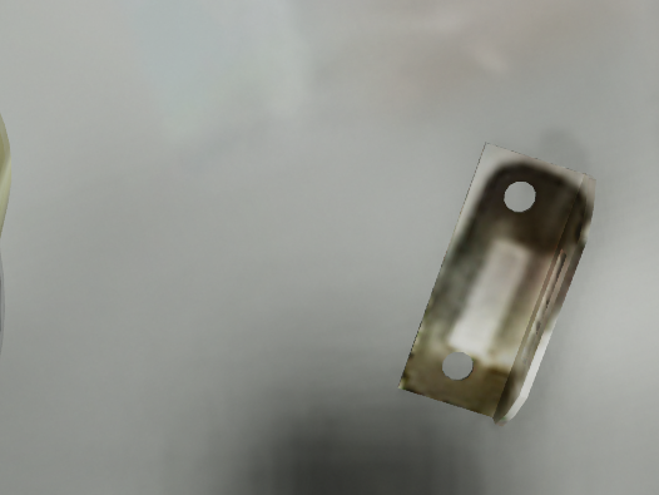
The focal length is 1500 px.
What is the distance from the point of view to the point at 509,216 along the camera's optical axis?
0.225 metres

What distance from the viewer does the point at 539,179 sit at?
0.224m

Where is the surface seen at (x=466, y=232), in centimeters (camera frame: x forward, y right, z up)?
(22.6, 2.0, 0.2)

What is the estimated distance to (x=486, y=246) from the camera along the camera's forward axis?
226 mm

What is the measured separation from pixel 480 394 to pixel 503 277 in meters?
0.019

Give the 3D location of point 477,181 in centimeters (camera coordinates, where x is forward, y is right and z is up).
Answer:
(22.4, 2.2, 1.0)

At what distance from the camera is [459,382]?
0.758 ft

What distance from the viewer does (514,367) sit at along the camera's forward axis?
22.9cm

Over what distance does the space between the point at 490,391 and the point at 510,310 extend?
0.043ft

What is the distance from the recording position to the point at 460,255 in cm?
22.6

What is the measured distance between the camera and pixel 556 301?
0.714ft

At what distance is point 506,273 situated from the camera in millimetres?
227

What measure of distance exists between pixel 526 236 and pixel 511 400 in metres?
0.024
